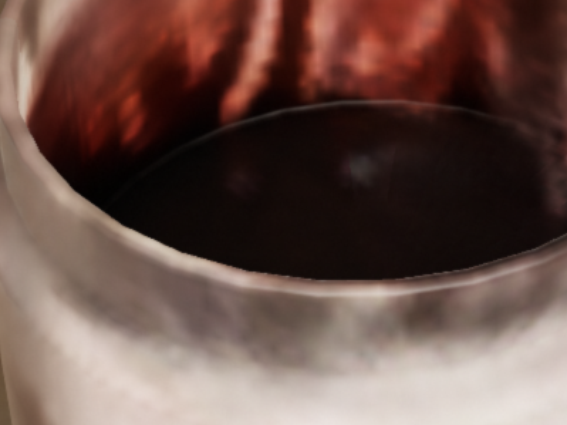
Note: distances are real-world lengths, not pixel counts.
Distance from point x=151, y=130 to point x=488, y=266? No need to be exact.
That's roughly 10 cm.

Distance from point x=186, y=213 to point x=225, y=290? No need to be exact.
That's roughly 8 cm.

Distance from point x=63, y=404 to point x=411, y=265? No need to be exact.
That's roughly 6 cm.

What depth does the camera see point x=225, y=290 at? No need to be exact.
The depth is 42 cm.

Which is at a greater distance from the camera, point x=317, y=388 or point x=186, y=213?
Point x=186, y=213, I'd say.

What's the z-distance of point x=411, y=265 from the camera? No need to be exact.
49 cm from the camera.

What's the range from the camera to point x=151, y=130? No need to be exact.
Estimated at 50 cm.

